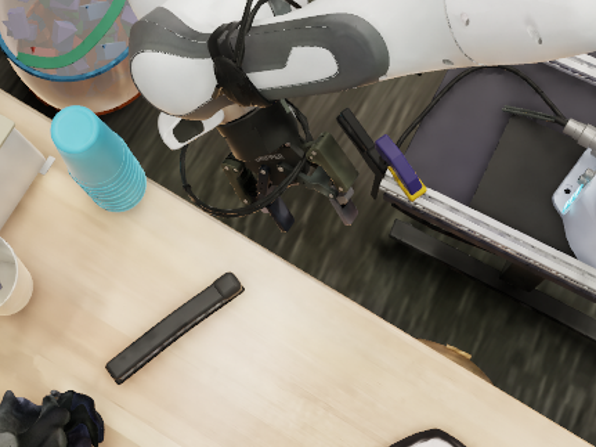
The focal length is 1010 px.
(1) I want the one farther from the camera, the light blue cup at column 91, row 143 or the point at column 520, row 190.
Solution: The point at column 520, row 190
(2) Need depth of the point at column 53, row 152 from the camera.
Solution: Approximately 1.3 meters
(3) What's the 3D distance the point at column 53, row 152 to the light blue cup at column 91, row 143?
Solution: Approximately 0.3 meters
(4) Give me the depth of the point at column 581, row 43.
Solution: Approximately 0.7 meters
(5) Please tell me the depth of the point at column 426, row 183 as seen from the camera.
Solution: Approximately 1.4 meters
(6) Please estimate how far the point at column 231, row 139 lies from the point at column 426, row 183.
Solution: Approximately 0.4 meters
